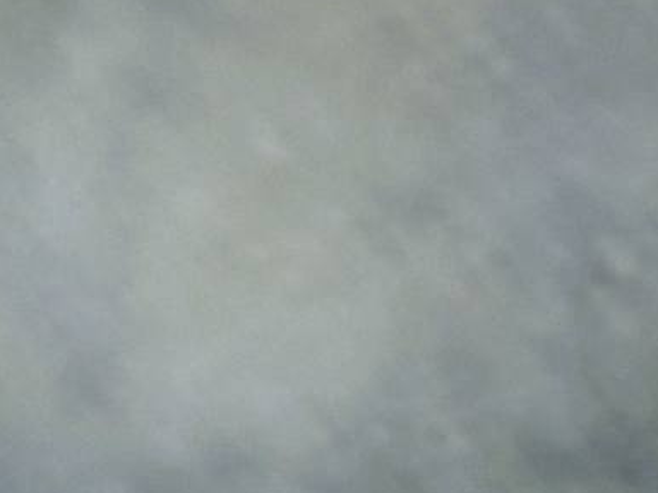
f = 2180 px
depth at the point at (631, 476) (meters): 0.43
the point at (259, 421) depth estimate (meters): 0.46
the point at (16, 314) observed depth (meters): 0.47
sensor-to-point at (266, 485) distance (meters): 0.46
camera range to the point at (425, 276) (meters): 0.42
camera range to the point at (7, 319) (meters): 0.47
